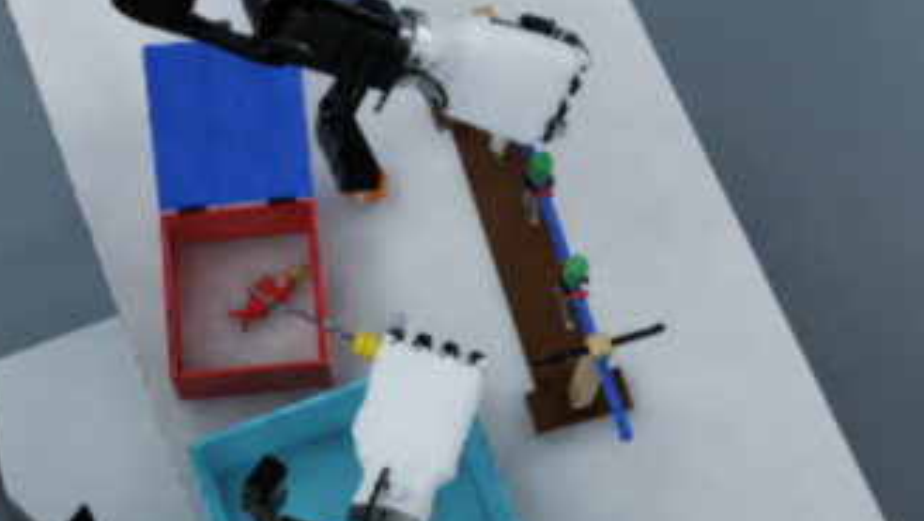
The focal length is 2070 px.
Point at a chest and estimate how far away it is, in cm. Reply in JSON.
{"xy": [226, 156], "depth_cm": 172.3}
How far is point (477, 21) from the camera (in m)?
1.47
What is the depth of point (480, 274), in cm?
178.7
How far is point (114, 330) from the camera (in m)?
2.42
